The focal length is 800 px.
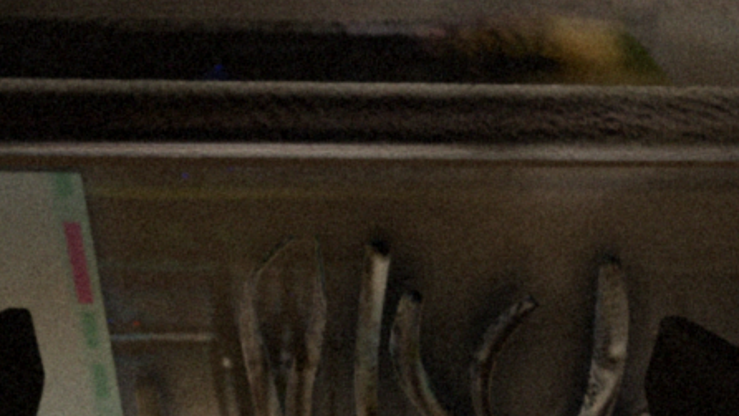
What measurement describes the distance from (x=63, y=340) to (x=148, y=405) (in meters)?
0.027

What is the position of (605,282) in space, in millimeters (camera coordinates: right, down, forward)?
(55, 17, 186)

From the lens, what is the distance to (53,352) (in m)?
0.198

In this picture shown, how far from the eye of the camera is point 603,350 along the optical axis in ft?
0.641

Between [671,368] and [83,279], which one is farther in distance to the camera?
[83,279]

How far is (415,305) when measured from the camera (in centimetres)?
17.9

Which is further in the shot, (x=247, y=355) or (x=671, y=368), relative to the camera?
(x=247, y=355)

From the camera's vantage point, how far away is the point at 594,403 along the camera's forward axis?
0.204 m

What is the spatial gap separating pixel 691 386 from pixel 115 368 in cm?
14.4

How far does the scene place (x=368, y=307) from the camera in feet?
0.614

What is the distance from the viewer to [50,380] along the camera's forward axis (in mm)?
203

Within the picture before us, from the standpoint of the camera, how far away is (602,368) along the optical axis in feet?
0.651

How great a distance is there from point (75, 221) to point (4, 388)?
77 mm

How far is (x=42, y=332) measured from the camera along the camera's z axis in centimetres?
19.4

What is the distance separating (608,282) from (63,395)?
13.8cm

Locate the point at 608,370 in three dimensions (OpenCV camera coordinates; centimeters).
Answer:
(5.9, 4.0, 19.8)
